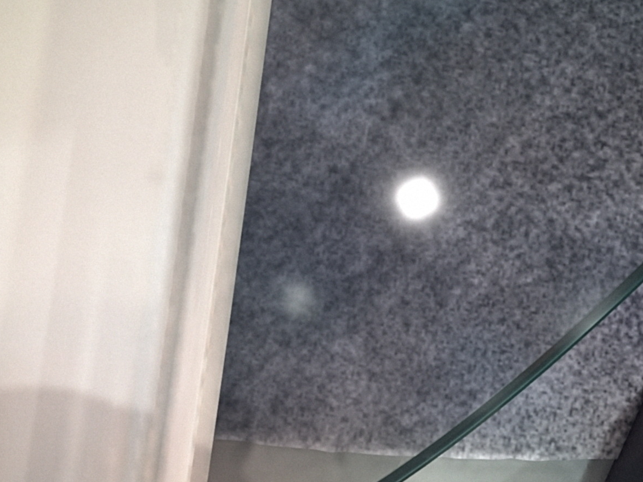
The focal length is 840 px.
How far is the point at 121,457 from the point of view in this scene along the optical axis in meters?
0.22

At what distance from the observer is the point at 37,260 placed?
21.7 cm

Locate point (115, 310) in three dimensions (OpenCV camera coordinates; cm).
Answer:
(-5.3, 1.8, 21.8)

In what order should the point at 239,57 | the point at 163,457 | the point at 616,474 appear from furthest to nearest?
the point at 616,474, the point at 163,457, the point at 239,57

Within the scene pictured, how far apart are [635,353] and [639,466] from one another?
82 millimetres

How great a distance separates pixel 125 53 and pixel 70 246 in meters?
0.05

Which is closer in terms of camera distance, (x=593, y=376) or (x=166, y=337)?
(x=166, y=337)

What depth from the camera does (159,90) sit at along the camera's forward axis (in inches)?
8.69

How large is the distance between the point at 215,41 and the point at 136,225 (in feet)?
0.17

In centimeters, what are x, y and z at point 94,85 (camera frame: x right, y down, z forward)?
(-5.9, -4.1, 21.9)

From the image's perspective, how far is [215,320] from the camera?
14.7 cm

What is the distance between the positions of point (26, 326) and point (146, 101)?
6.6cm

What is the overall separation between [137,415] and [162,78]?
8.8 cm

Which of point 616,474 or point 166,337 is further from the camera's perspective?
point 616,474

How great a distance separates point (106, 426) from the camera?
0.22 metres

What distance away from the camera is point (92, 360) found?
21.7 cm

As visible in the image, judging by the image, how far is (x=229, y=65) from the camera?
177mm

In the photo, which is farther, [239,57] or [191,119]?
[191,119]

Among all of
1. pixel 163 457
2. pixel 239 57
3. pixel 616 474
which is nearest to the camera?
pixel 239 57

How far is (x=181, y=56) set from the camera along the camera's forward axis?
221 millimetres

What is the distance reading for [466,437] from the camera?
0.61 m

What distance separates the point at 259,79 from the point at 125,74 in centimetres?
8.3

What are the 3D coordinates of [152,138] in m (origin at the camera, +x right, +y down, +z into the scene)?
(-0.044, -0.027, 0.220)
